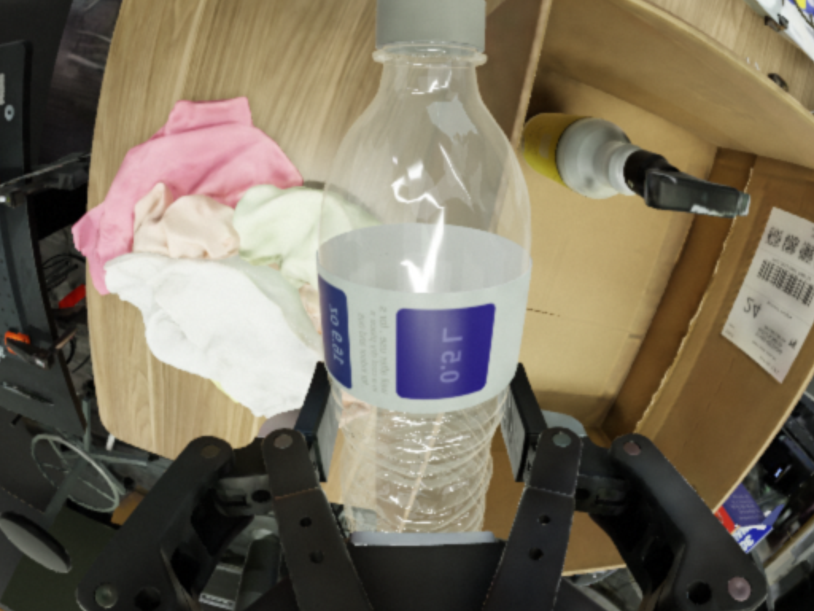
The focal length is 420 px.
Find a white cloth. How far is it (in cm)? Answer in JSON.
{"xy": [242, 306], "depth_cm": 38.2}
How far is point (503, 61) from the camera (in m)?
0.205
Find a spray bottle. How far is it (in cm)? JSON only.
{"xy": [581, 164], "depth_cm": 29.1}
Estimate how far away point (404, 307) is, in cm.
9.7
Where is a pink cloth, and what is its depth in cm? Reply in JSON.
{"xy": [199, 163], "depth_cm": 40.0}
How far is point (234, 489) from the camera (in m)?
0.093
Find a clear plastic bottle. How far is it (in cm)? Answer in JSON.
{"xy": [399, 333], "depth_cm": 10.0}
